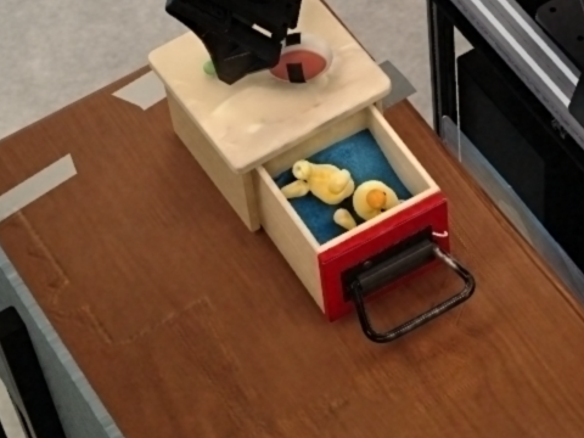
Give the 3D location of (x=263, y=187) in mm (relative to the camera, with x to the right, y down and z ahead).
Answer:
(-23, -25, 1673)

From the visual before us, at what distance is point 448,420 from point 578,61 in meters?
0.356

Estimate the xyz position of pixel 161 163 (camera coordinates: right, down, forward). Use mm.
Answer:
(-112, -48, 1789)

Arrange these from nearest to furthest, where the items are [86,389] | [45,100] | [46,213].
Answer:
[86,389], [46,213], [45,100]

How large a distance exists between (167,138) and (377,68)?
21.4cm

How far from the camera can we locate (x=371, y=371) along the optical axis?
5.405 feet

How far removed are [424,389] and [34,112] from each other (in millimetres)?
1182

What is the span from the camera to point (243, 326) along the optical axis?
1.683 meters

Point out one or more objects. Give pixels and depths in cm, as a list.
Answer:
- wooden drawer (398,252): 165.0 cm
- yellow duck toy (319,183): 167.1 cm

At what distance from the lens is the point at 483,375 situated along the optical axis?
1.636 metres

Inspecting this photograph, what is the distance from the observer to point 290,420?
64.11 inches

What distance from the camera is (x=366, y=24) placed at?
273.4cm

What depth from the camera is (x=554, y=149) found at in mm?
1997

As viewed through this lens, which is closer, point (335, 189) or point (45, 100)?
point (335, 189)

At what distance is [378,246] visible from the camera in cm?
163.1

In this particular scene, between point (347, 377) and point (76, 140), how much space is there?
34.5 cm

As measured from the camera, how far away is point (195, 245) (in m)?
1.735

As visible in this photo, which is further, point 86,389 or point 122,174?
point 122,174
